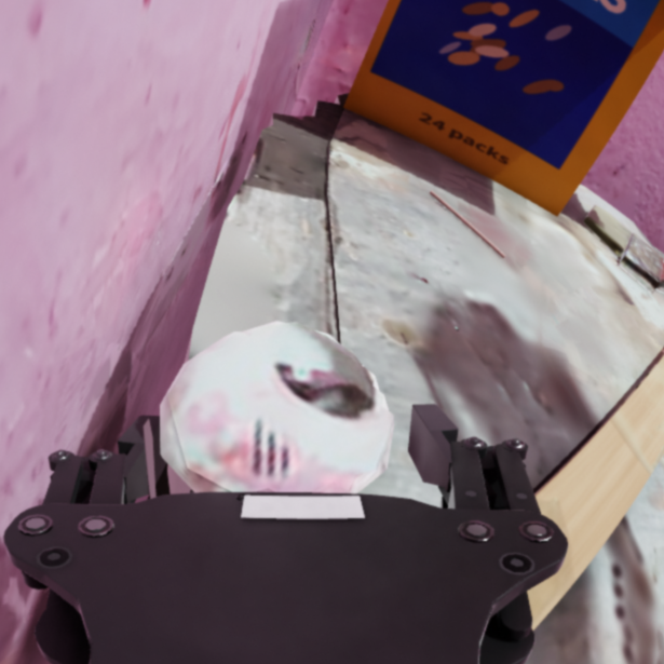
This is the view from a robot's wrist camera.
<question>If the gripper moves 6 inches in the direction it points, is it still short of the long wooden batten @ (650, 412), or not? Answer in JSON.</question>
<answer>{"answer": false}</answer>
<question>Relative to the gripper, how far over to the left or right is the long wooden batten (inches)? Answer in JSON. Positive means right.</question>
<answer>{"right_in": 8.0}</answer>
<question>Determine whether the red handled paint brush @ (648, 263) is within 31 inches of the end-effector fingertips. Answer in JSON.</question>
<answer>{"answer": true}</answer>
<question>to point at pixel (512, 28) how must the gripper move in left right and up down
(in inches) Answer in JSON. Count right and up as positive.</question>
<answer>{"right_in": 6.9, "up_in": 8.7}</answer>
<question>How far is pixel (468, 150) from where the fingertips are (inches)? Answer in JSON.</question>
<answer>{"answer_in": 13.8}</answer>
